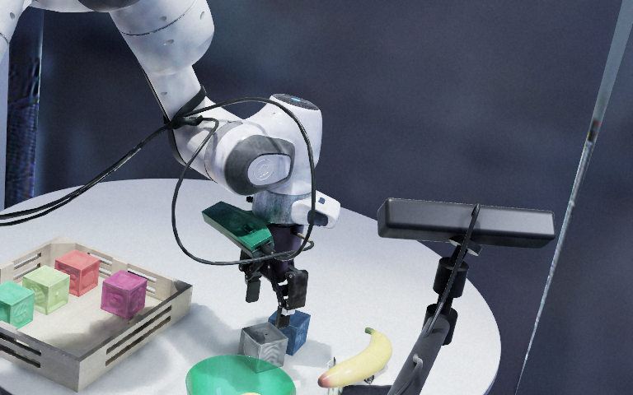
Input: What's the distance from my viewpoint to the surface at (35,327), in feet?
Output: Relative to the camera, the surface at (35,327) sits at a depth of 4.8ft.
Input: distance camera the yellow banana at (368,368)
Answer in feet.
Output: From the viewpoint of this photo, the yellow banana at (368,368) is 4.4ft away.
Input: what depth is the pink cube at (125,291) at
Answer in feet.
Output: The camera sees the pink cube at (125,291) at a depth of 5.0ft.
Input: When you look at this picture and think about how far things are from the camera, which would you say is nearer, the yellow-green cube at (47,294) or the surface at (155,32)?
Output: Between the yellow-green cube at (47,294) and the surface at (155,32), the one that comes first in depth is the surface at (155,32).
